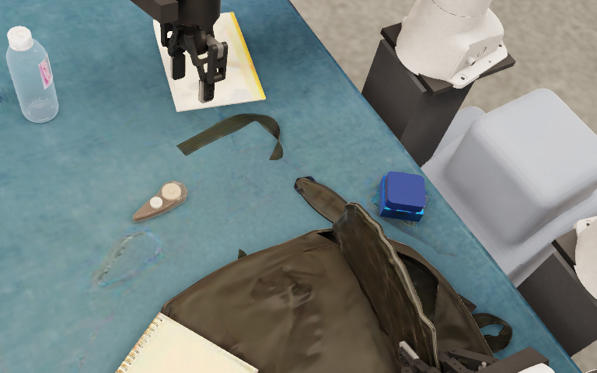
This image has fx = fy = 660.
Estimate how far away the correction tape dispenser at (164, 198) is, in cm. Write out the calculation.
Physical span ≈ 9.0 cm
Opposite edges: (133, 217), (185, 186)
Span in the image = √((185 - 133)² + (217 - 186)²) = 61 px
Distance from the camera = focal length × physical span / span in the image = 660 × 9.0 / 61 = 97.4 cm
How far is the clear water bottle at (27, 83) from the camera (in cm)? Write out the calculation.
Physical span ≈ 5.5 cm
Opposite edges: (14, 87), (52, 76)
Span in the image = √((52 - 14)² + (87 - 76)²) = 40 px
Distance from the camera = focal length × physical span / span in the image = 660 × 5.5 / 40 = 90.8 cm
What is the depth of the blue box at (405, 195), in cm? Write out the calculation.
Physical span ≈ 7.3 cm
Opposite edges: (379, 192), (425, 199)
Span in the image = √((425 - 379)² + (199 - 192)²) = 47 px
Distance from the camera = focal length × physical span / span in the image = 660 × 7.3 / 47 = 102.5 cm
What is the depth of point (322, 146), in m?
1.082
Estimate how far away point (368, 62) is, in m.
2.306
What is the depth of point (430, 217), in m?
1.039
